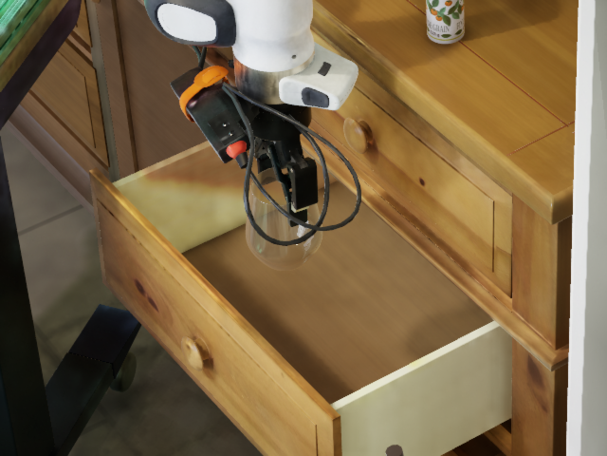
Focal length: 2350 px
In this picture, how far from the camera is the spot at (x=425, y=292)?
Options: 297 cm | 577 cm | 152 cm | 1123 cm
297 cm
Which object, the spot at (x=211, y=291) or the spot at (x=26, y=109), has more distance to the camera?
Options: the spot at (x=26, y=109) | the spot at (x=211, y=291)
the spot at (x=26, y=109)
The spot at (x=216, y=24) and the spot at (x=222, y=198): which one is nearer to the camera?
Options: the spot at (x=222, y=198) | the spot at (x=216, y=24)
the spot at (x=216, y=24)
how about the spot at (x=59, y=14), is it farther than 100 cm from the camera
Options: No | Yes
Yes
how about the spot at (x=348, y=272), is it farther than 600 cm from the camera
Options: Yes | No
No
